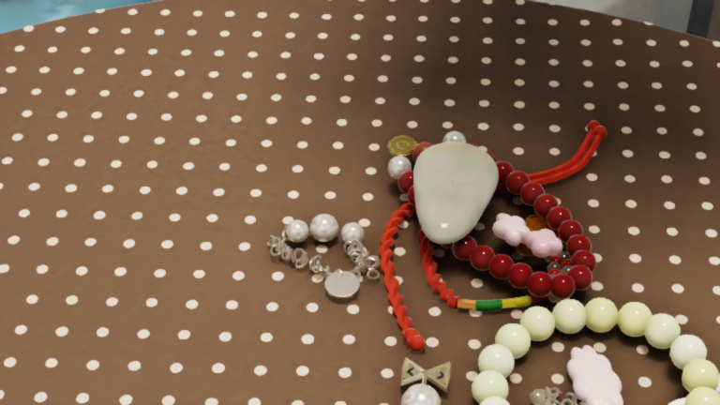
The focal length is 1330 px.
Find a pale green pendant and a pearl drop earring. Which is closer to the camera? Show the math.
Pale green pendant: pixel (458, 187), depth ≈ 40.8 cm
Pearl drop earring: pixel (427, 394), depth ≈ 36.2 cm
Compare the depths: 36.2 < 40.8
Answer: pearl drop earring
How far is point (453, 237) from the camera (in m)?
0.397
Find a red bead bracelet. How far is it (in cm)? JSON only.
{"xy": [557, 221], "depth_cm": 41.1}
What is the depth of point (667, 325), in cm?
37.8
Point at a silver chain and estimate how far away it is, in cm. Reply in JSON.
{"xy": [348, 279], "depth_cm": 40.4}
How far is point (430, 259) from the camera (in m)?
0.410
